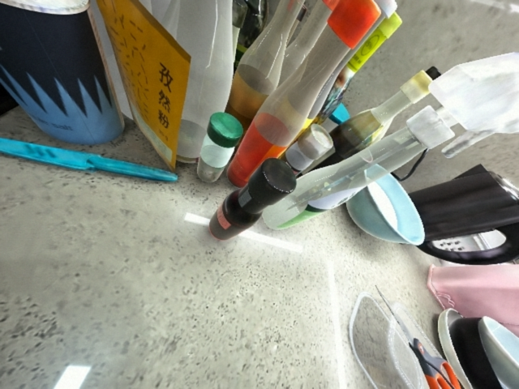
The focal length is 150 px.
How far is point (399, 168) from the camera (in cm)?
50.1
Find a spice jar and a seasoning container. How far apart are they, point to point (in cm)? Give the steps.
Spice jar: at (215, 165), depth ~ 21.6 cm
Seasoning container: at (298, 152), depth ~ 25.5 cm
Offset across the image ~ 13.1 cm
Depth offset = 25.5 - 21.6 = 3.9 cm
Total distance = sqrt(offset across the image**2 + depth offset**2) = sqrt(13.1**2 + 3.9**2) = 13.7 cm
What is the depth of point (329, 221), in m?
0.373
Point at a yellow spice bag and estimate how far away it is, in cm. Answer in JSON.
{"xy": [135, 34], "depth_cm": 13.3}
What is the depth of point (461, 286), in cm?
41.5
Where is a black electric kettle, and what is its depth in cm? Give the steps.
Location: (451, 207)
Edges: (463, 173), (463, 263)
Apparent size = 263 - 173 = 90 px
Real size ~ 23.6 cm
Distance = focal length * real size / apparent size = 150 * 23.6 / 90 = 39.3 cm
